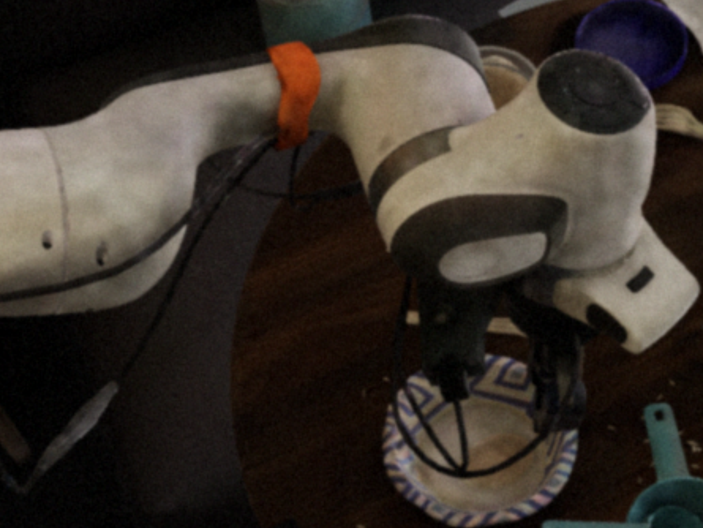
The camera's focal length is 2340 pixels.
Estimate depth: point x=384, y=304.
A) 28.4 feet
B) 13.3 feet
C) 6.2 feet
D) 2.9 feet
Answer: C)
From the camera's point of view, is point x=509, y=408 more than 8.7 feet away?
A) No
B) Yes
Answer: A)
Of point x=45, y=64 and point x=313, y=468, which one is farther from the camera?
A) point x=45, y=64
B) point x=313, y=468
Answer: A)
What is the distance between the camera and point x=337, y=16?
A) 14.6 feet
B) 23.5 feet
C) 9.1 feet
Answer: C)
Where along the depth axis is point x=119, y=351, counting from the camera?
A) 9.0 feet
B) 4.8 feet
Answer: A)
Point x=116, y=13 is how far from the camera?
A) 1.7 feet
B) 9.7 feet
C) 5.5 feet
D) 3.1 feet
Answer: B)
